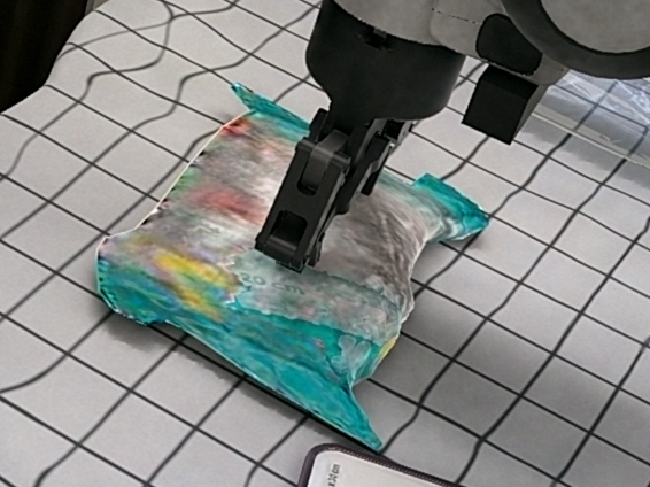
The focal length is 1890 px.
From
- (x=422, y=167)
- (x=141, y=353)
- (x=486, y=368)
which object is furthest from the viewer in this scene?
(x=422, y=167)

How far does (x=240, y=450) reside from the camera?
87.1 centimetres

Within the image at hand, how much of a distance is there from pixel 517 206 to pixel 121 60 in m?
0.251

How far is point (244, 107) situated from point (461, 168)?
135 millimetres

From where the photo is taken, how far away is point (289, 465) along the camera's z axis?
0.872 metres

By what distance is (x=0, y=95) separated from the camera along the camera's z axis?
1429 mm

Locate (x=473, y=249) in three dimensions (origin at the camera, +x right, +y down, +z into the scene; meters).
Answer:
(0.084, 0.004, 1.063)

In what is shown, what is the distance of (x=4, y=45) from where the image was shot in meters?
1.401

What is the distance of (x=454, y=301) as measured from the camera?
1016 millimetres

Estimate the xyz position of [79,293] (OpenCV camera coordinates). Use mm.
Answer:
(-122, 25, 933)

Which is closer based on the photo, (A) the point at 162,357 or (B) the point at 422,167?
(A) the point at 162,357

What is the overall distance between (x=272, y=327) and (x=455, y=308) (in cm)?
13.5

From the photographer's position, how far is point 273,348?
0.910 m

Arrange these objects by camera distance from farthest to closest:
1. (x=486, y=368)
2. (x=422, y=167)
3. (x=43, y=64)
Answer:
(x=43, y=64) > (x=422, y=167) > (x=486, y=368)

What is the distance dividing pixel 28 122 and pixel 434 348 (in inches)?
10.30

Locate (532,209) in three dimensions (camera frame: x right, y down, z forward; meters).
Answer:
(0.122, -0.020, 1.112)

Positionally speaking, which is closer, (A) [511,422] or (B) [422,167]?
(A) [511,422]

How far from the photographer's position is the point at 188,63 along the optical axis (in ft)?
3.739

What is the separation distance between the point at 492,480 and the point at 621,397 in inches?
4.63

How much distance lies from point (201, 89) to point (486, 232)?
7.47 inches

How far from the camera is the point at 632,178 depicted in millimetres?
1179

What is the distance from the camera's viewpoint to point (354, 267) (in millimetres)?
945

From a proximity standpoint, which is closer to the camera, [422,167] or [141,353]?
[141,353]
